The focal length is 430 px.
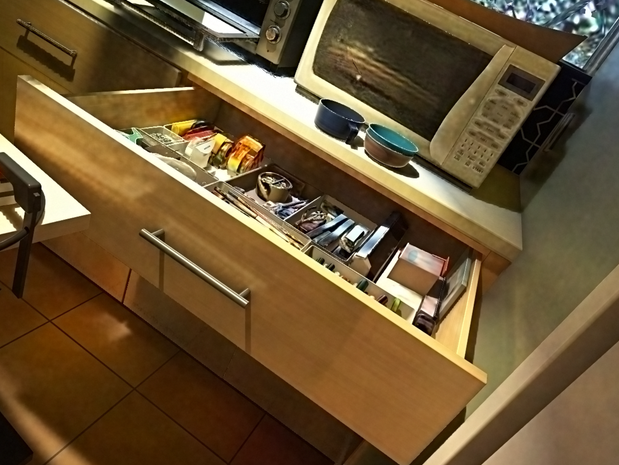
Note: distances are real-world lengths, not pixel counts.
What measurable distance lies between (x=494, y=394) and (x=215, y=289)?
40.4 centimetres

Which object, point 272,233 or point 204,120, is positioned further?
point 204,120

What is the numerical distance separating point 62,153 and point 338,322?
20.27 inches

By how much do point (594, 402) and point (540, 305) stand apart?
8.34 inches

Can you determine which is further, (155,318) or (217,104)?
(155,318)

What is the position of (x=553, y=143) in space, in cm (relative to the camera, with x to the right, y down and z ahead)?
(64.6, -23.5, 112.5)

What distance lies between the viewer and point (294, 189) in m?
1.04

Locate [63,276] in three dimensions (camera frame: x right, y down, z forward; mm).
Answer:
(-869, 155, 1510)

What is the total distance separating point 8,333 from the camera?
1264 mm

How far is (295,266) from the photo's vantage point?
1.878 feet

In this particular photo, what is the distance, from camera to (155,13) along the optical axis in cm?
116.6

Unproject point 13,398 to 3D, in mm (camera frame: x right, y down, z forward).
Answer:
(-782, 437, 1127)

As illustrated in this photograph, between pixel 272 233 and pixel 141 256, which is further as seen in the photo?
pixel 141 256

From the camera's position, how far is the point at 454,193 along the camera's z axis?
3.054ft

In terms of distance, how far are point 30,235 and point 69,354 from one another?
0.89m

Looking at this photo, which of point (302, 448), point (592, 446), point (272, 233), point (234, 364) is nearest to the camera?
point (592, 446)

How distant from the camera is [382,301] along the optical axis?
0.76m

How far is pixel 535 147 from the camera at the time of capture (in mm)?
1314

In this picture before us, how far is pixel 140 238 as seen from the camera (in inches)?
26.68

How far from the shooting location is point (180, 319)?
1275 millimetres

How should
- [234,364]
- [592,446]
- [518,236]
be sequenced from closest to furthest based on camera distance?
1. [592,446]
2. [518,236]
3. [234,364]

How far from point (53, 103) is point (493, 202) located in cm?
90.2

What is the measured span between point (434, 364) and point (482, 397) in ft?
0.31
